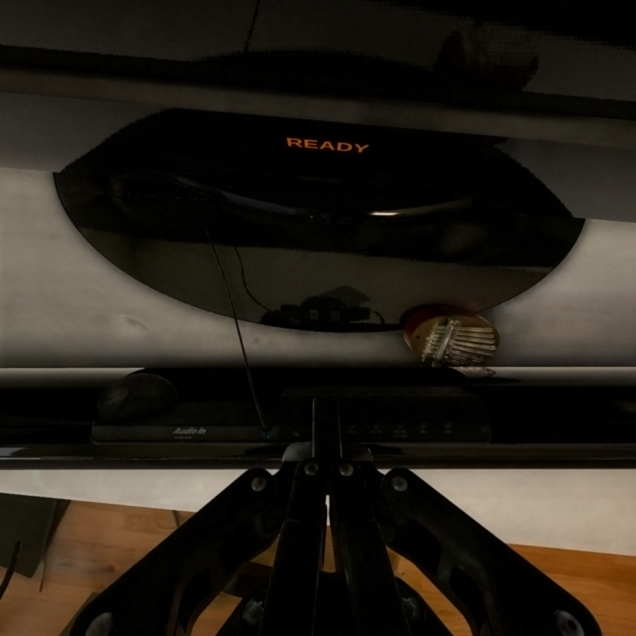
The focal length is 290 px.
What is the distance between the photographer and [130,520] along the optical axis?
89.8 cm

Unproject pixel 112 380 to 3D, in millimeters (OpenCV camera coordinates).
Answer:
(-128, 39, 181)

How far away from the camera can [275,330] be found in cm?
23.5

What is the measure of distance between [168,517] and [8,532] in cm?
49.4

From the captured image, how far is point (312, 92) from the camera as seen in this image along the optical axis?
0.10 m

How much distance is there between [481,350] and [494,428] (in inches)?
2.69

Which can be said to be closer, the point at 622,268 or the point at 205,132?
the point at 205,132

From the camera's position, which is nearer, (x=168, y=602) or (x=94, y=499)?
(x=168, y=602)

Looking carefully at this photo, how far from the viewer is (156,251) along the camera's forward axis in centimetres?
22.2

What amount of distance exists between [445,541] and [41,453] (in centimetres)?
20.0

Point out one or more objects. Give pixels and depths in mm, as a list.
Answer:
- small kalimba [431, 336]: 208 mm

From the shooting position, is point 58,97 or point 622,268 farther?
point 622,268

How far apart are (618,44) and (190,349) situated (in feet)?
0.86

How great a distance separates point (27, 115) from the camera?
12.2 cm

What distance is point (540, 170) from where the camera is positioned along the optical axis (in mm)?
131

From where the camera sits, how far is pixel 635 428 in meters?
0.16

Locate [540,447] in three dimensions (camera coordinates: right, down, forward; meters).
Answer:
(0.119, 0.070, 0.156)

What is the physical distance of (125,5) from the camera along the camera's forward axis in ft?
0.26
